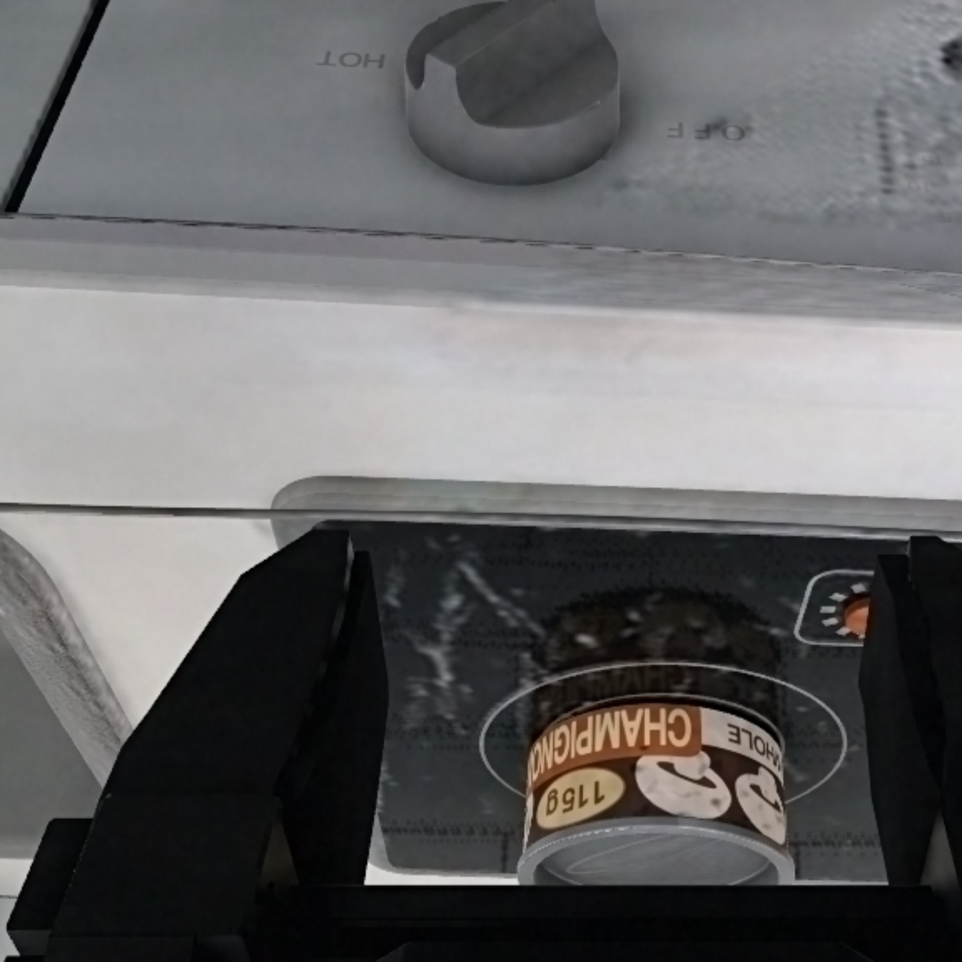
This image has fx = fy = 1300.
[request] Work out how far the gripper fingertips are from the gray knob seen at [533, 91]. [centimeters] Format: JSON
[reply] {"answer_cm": 12.5}
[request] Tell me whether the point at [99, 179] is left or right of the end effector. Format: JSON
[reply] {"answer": "left"}
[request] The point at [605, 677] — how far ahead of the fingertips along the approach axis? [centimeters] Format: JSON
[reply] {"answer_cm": 9.7}
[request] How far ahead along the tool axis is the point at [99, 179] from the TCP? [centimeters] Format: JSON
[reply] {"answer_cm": 11.1}
